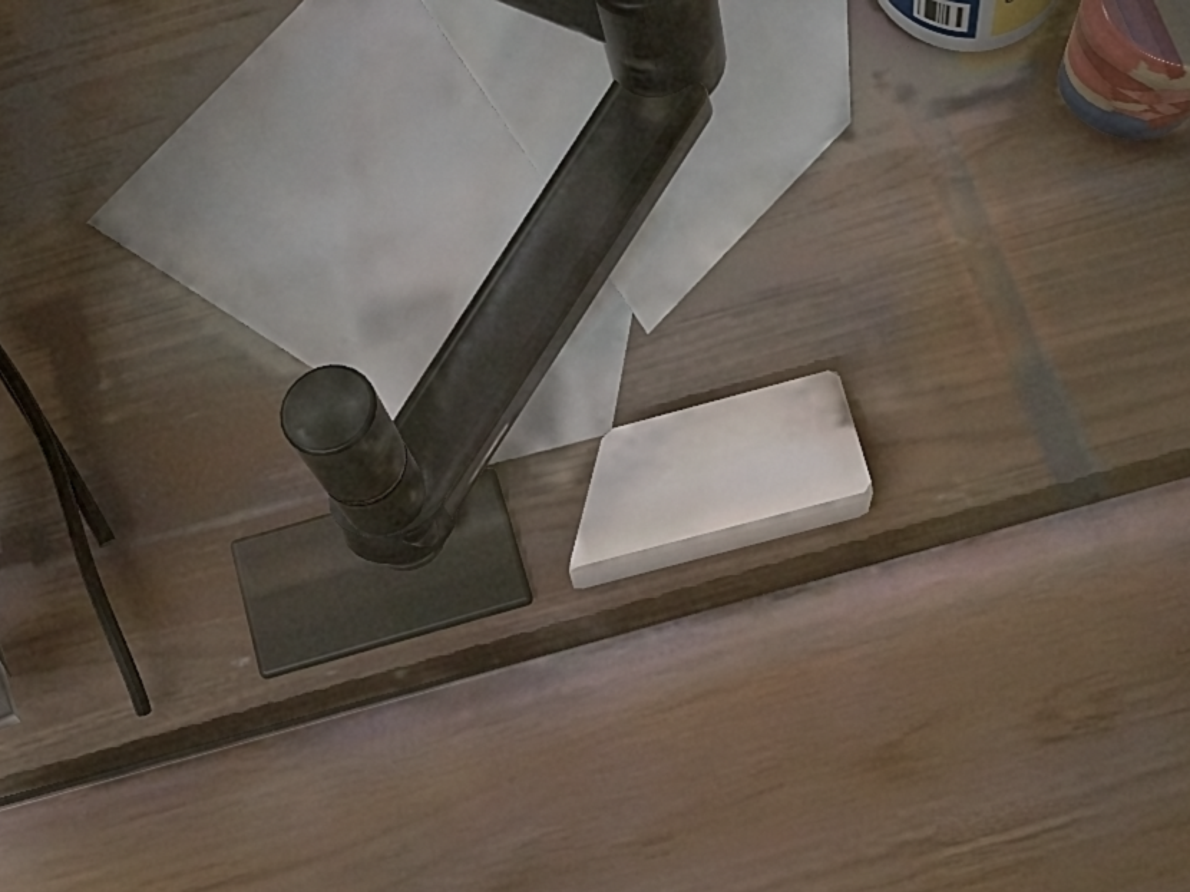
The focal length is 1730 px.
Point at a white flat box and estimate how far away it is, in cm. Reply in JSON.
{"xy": [724, 484], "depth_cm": 76.8}
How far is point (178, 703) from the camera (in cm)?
80.0
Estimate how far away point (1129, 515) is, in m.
0.724
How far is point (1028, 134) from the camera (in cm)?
84.2
